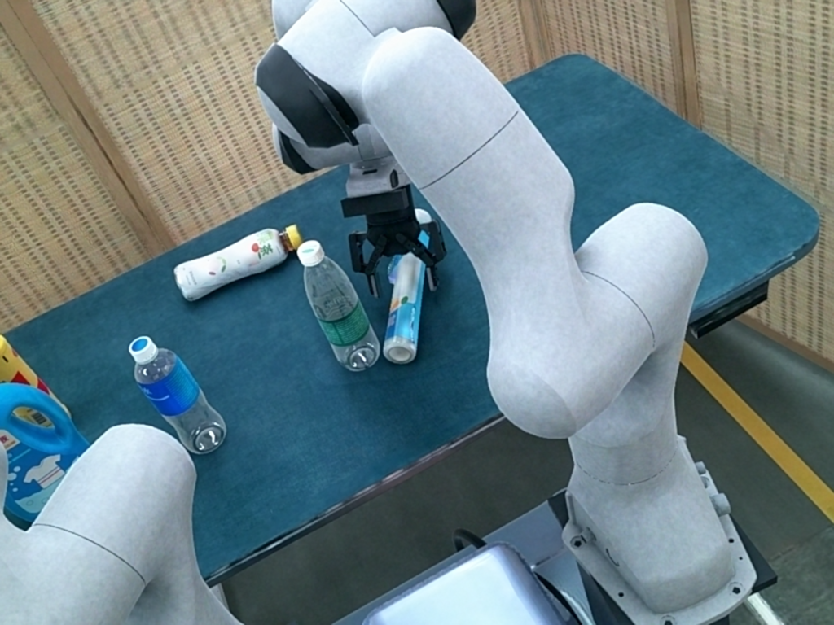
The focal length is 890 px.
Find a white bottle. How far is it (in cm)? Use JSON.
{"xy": [207, 280], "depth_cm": 149.7}
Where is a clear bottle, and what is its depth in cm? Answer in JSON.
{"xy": [364, 348], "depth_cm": 128.0}
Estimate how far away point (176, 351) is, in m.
1.454
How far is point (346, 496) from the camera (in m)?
1.167
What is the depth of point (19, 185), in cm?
173.7
